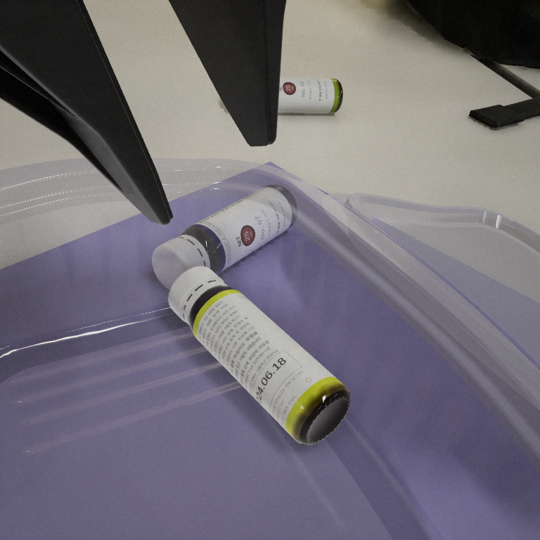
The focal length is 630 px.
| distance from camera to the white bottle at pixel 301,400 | 19.6 centimetres |
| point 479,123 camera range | 47.7 centimetres |
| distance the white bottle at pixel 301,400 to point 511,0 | 53.3 centimetres |
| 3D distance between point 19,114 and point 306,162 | 17.9 centimetres |
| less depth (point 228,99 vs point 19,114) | Point 228,99 |
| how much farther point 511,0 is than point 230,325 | 36.8 centimetres |
